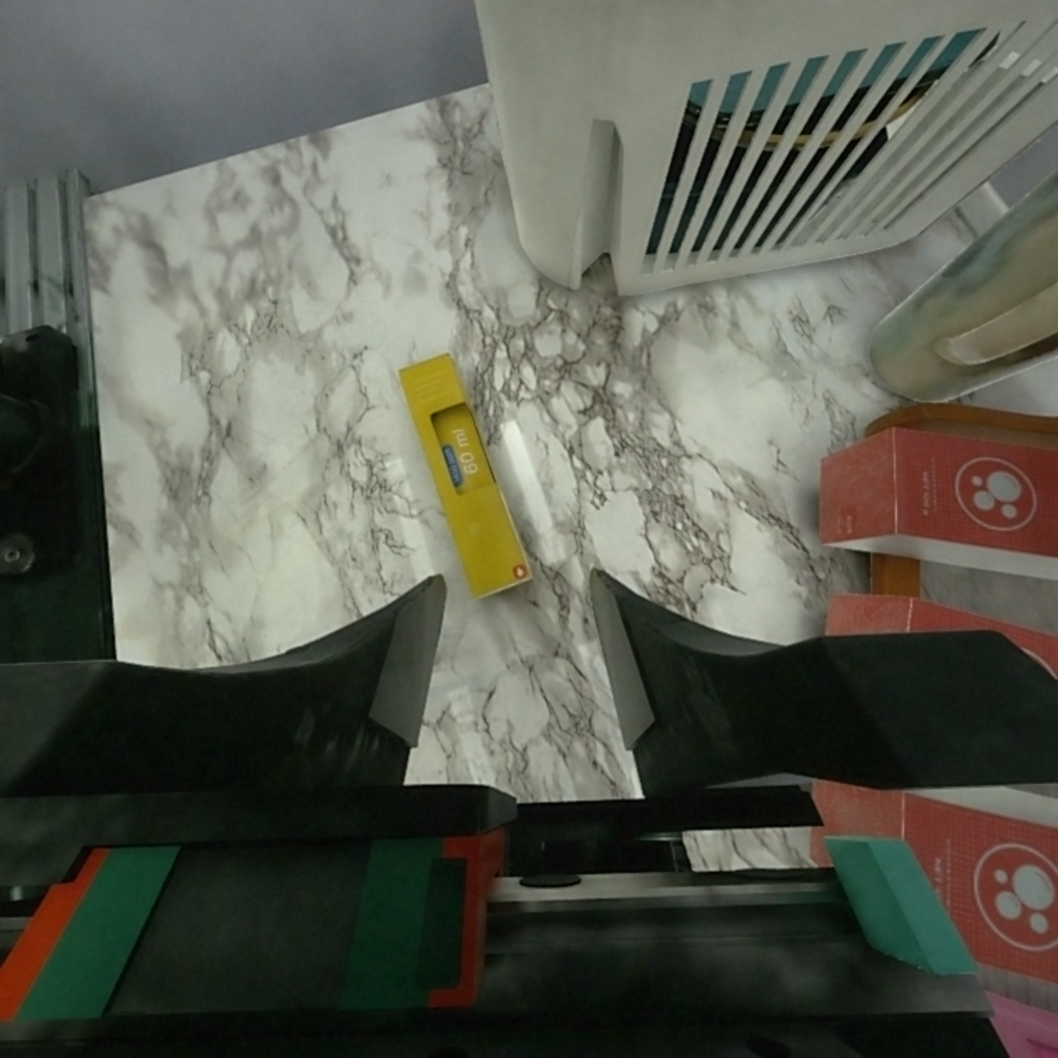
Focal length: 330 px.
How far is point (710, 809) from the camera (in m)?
0.062
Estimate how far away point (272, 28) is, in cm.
27.7
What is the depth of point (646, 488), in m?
0.232
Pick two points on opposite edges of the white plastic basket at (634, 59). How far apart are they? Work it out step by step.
True size ~ 31.3 cm
Edges: (501, 148), (1029, 148)
Apparent size = 1029 - 501 = 528 px
